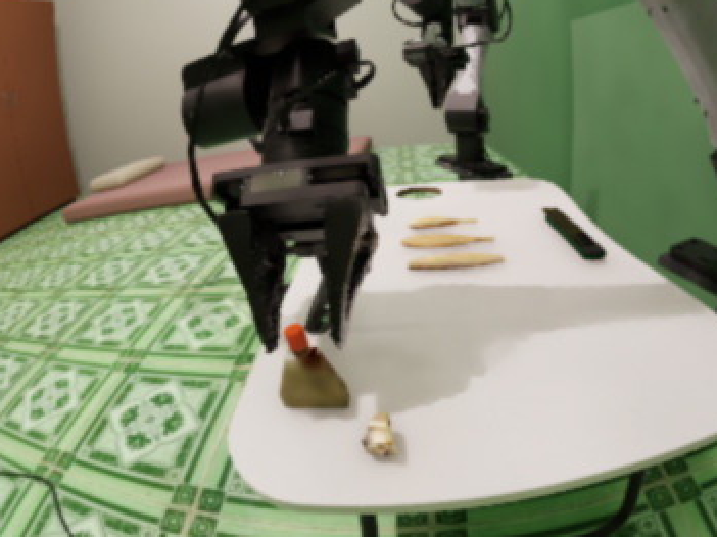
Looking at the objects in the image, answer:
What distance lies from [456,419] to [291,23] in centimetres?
26.0

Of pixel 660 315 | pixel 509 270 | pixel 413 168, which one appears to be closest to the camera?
pixel 660 315

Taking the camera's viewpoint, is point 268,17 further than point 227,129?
No

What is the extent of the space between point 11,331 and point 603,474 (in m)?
1.40

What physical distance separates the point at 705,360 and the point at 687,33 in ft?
0.79

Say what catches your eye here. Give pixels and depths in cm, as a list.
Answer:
- utility knife (560, 225): 41.1 cm
- gold ring (383, 446): 18.4 cm
- flat brown wooden paddle (444, 239): 42.4 cm

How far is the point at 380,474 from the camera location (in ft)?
0.60

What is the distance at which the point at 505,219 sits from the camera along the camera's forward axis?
481 mm

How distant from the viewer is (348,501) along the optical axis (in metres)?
0.17

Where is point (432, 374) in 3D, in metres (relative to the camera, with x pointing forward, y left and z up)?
(0.247, -0.048, -0.071)

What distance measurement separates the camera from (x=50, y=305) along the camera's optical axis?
991mm

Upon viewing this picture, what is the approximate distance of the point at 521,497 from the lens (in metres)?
0.16

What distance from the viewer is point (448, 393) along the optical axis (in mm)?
229

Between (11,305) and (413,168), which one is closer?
(11,305)

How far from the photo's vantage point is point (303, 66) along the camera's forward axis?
229 millimetres

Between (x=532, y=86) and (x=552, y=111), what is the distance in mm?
258

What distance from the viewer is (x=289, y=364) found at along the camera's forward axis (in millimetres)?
215

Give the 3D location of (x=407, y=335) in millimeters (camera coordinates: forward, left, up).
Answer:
(289, -37, -52)
